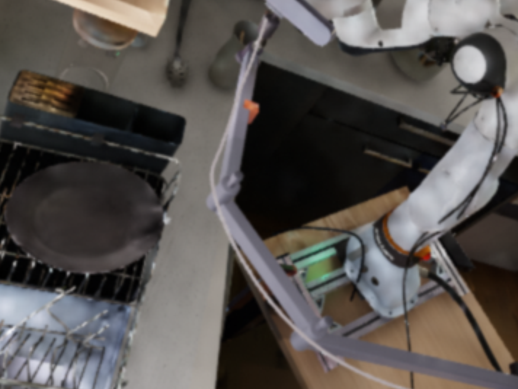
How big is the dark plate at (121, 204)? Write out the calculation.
Actual size ~ 24.5 cm
Edge pixels: (4, 217), (164, 217)
Size in the image = 164 - 4 = 160 px
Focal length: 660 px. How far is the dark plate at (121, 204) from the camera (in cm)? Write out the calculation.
Depth = focal length * actual size / size in the image = 660 * 24.5 / 160 = 101.1 cm
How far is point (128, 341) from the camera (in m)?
1.06
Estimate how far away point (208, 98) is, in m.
1.51
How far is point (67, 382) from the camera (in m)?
1.01
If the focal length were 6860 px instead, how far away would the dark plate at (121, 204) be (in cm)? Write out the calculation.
Depth = focal length * actual size / size in the image = 6860 * 24.5 / 160 = 1050.4 cm
